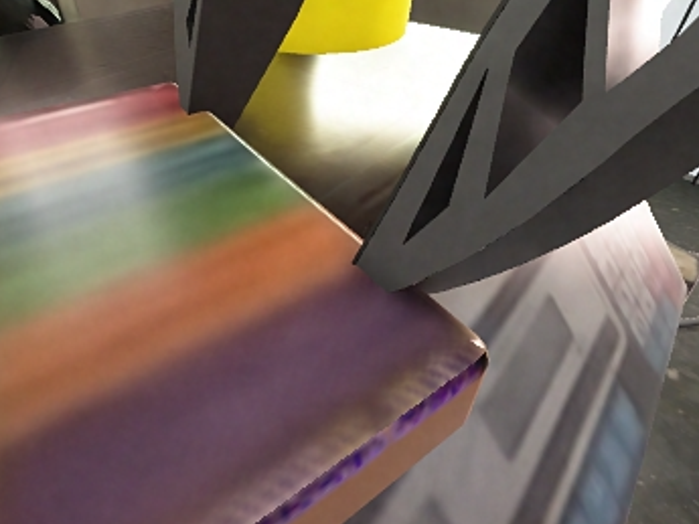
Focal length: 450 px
Q1. Is the point at [124, 19] in front of the point at [37, 67], as seen from the camera? True or false?
A1. False.

Q2. How much greater is the camera distance to the point at [387, 73] than to the point at [288, 357]?
A2. 12.2 cm.

Q3. Distance of the point at [282, 142] relative to the point at [331, 415]?
A3. 9.8 cm.

Q4. The point at [331, 415]: less than 8.5 cm from camera? True or false?
A4. True.

Q5. Need to know how much deeper the point at [67, 71] is than the point at [282, 142].
A5. 3.5 cm.

